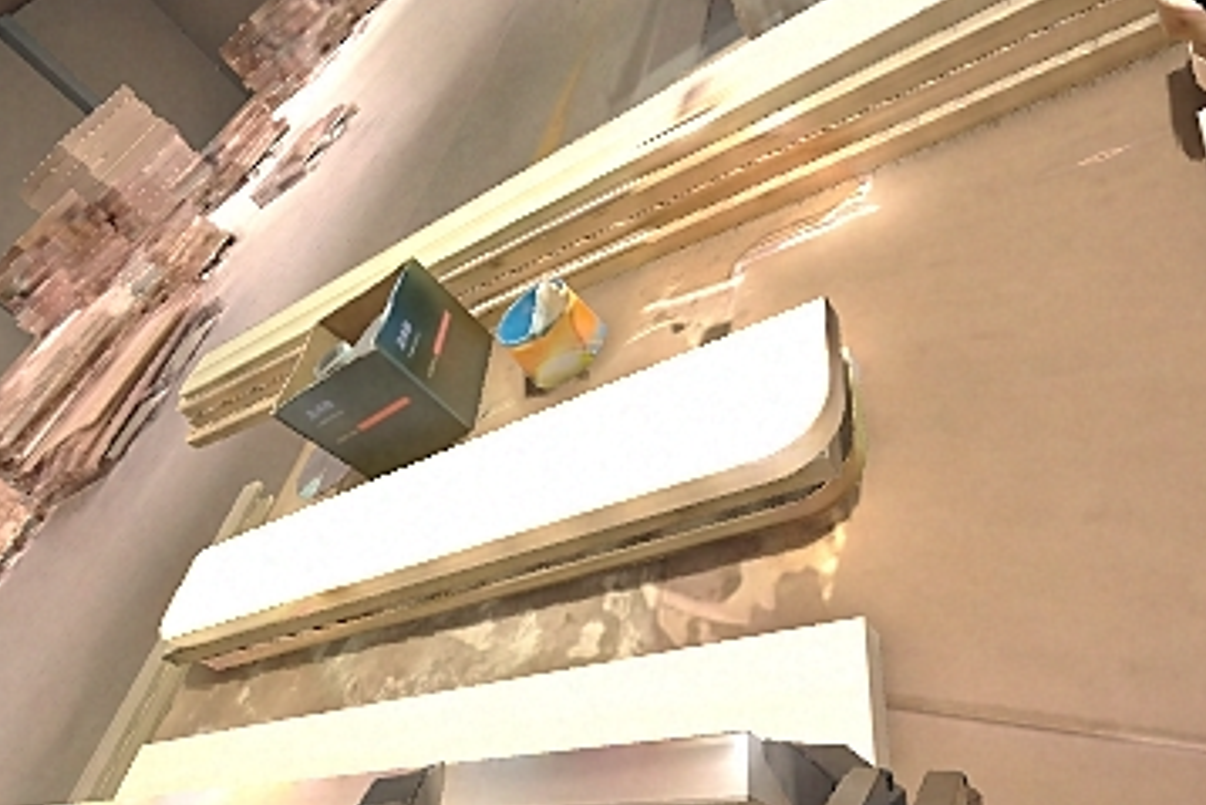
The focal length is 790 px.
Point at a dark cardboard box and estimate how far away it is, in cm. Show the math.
Pixel: (442, 341)
Edges: (323, 447), (464, 306)
Size in the image = √((464 − 323)² + (447 − 306)²) = 199 px
True size ≈ 18.2 cm
Depth = focal length × true size / size in the image = 790 × 18.2 / 199 = 72.3 cm
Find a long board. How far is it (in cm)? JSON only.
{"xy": [1133, 45], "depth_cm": 45.1}
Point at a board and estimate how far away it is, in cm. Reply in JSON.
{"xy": [469, 520], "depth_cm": 49.0}
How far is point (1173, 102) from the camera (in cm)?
42.2
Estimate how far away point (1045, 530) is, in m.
0.326
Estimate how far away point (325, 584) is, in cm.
55.6
